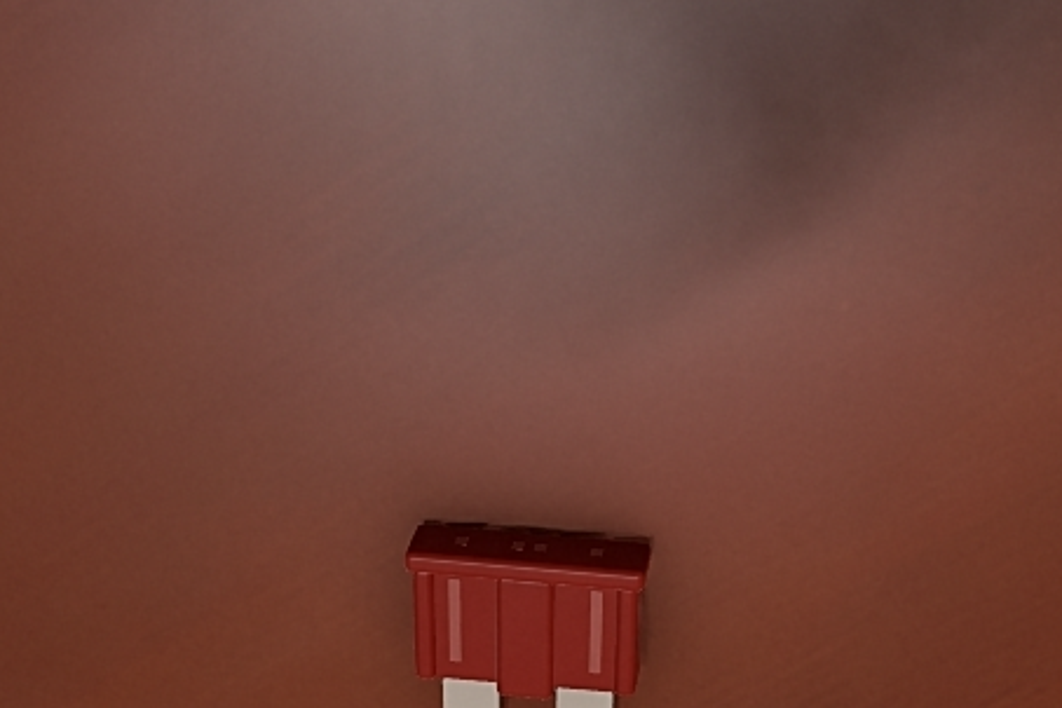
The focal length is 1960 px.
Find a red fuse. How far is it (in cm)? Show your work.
Pixel: (484, 622)
Edge pixels: (415, 630), (639, 649)
Apparent span = sqrt((639 - 415)^2 + (649 - 630)^2) = 225 px
Real span: about 1.8 cm
Depth = focal length * real span / apparent span = 1960 * 1.8 / 225 = 15.7 cm
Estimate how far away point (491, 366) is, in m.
0.15
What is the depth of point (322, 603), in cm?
16.6
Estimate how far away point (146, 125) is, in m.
0.15
